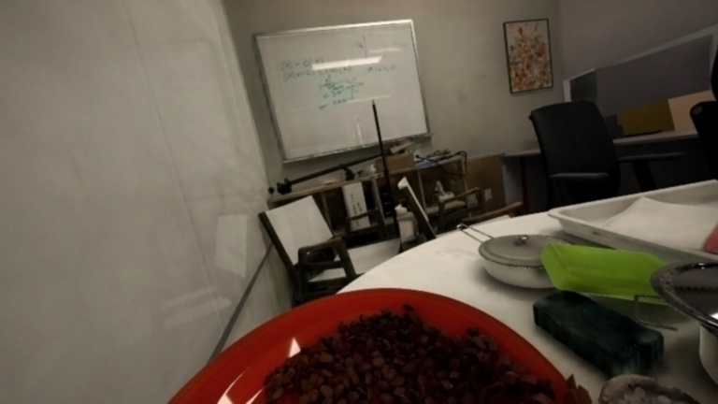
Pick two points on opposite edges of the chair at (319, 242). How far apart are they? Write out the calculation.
Actual span ~ 60.4 cm
Edges: (282, 261), (381, 213)
Span in the image = sqrt((381 - 282)**2 + (261 - 213)**2) = 110 px
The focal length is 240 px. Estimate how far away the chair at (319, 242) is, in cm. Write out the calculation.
Distance = focal length * actual span / span in the image = 240 * 60.4 / 110 = 131.8 cm
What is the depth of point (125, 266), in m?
0.34
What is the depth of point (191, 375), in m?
0.42
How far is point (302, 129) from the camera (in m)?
1.81
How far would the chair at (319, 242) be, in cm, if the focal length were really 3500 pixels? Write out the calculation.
Distance = focal length * actual span / span in the image = 3500 * 60.4 / 110 = 1921.8 cm
